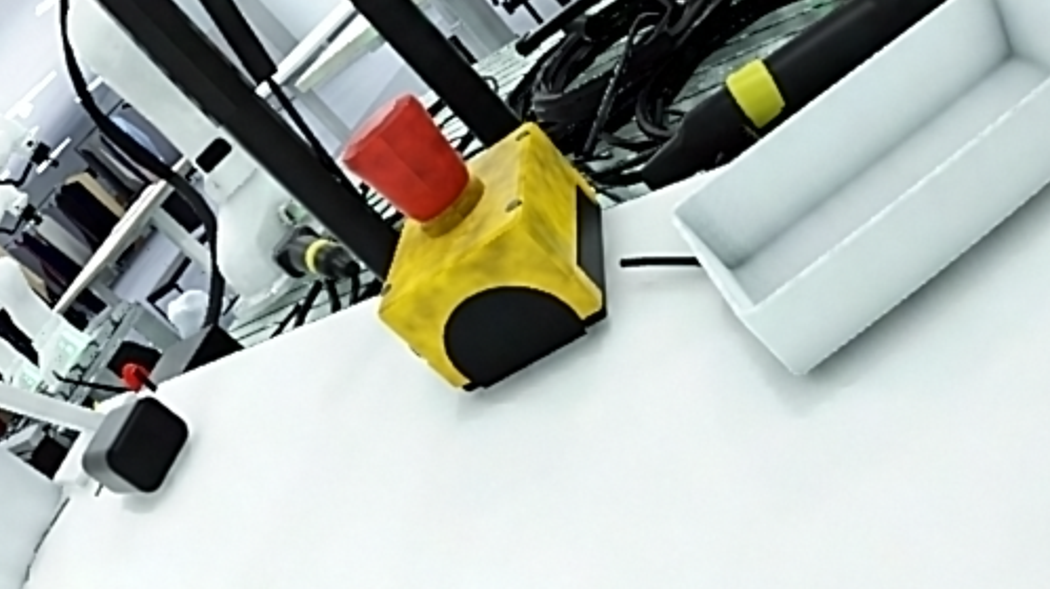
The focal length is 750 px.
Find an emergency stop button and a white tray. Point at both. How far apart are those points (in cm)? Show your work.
Emergency stop button: at (487, 232), depth ~ 23.3 cm
White tray: at (1008, 99), depth ~ 19.3 cm
Gap in the image plane ~ 16.0 cm
Depth gap = 23.3 - 19.3 = 4.0 cm
Total distance = sqrt(gap in the image plane**2 + depth gap**2) = sqrt(16.0**2 + 4.0**2) = 16.5 cm
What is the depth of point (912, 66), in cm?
20.2
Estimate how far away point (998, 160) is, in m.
0.16
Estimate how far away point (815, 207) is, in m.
0.22
